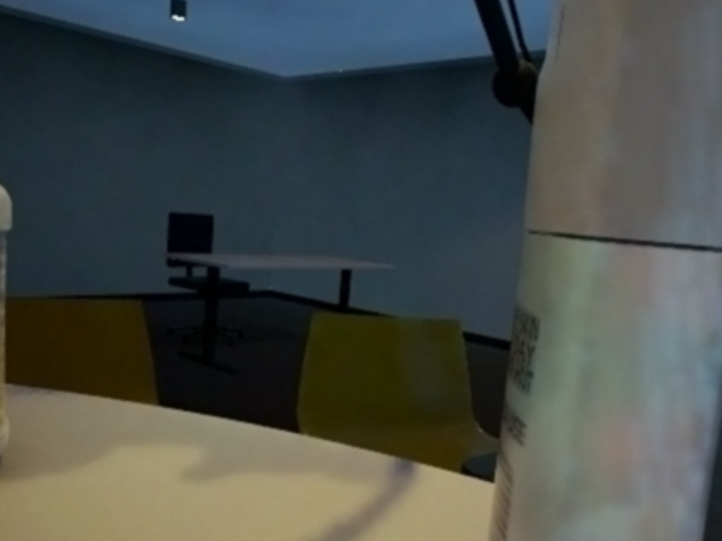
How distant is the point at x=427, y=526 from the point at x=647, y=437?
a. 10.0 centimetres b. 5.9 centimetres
a. 10.0 centimetres
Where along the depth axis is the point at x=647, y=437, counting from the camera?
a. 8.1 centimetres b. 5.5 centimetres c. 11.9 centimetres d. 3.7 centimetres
a. 8.1 centimetres
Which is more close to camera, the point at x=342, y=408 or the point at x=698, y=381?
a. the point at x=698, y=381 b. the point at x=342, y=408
a. the point at x=698, y=381
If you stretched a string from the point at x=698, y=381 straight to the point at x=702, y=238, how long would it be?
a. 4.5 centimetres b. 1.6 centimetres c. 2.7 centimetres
b. 1.6 centimetres
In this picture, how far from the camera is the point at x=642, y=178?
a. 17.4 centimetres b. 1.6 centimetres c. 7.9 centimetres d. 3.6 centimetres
c. 7.9 centimetres
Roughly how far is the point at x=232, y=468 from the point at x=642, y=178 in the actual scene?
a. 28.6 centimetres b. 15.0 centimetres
b. 15.0 centimetres
